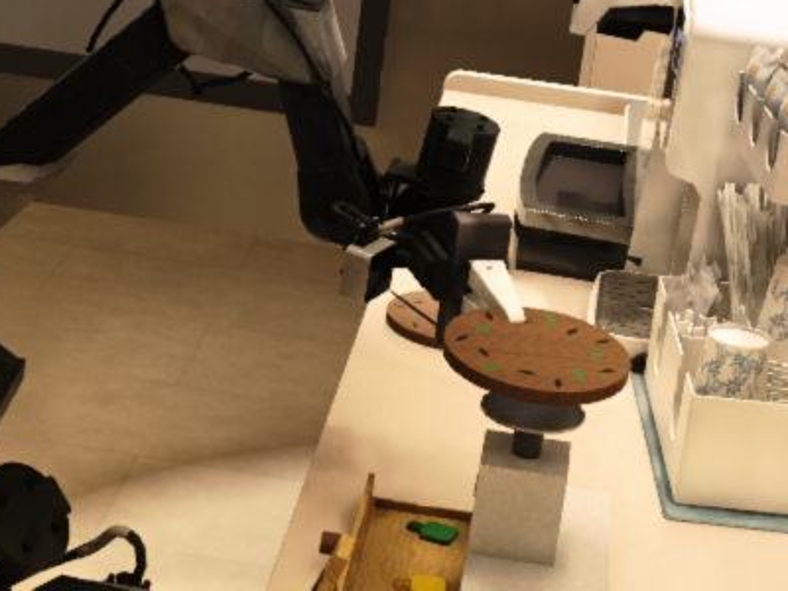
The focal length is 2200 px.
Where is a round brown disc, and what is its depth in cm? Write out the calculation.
Position in the image: (499, 353)
Edge pixels: (443, 340), (630, 371)
Size in pixels = sqrt((630 - 443)^2 + (371 - 340)^2) = 190 px
Actual size: about 13.5 cm
Distance from the camera = focal length * actual size / size in pixels = 2200 * 13.5 / 190 = 156.3 cm
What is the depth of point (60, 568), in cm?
340.7
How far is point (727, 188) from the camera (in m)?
2.011
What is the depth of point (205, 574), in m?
3.445
